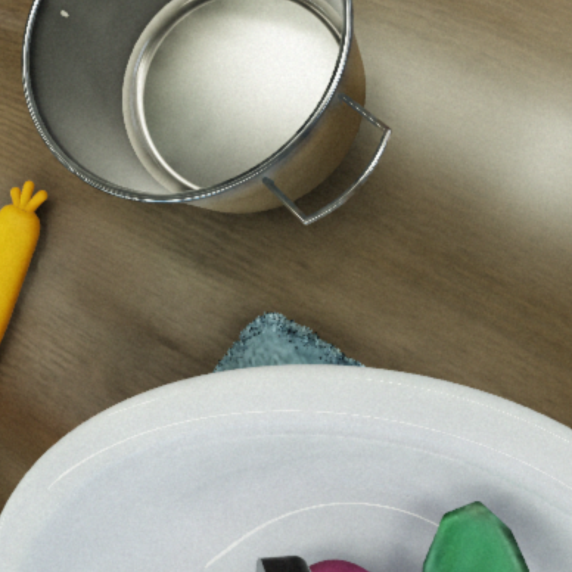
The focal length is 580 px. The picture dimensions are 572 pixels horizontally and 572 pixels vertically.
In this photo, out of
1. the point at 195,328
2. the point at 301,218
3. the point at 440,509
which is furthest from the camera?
the point at 195,328

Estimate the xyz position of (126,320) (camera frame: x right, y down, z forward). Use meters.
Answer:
(-0.061, 0.013, 0.216)

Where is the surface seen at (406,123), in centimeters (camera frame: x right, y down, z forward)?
(4.2, -5.5, 19.2)

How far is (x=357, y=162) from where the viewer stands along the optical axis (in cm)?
19.6

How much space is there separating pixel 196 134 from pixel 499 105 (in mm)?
108

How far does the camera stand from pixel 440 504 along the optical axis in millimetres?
164

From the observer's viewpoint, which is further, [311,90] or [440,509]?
[311,90]

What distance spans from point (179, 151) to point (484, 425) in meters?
0.15

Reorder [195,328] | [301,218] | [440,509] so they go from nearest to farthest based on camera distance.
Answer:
[301,218] < [440,509] < [195,328]

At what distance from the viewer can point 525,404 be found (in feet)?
0.61

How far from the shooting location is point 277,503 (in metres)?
0.18

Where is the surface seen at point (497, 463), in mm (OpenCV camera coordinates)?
(39, 31, 99)

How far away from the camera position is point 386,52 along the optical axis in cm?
19.2

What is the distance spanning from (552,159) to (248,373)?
13.4cm

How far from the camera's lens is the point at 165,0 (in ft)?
0.65

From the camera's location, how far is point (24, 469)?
230 mm

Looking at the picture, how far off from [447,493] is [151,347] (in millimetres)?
119

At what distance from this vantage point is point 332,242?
19.9cm

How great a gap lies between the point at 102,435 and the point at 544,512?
0.366 ft

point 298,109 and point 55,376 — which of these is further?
point 55,376

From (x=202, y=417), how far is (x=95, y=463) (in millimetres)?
31

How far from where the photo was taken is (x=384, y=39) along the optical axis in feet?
0.63

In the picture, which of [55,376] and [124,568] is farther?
[55,376]
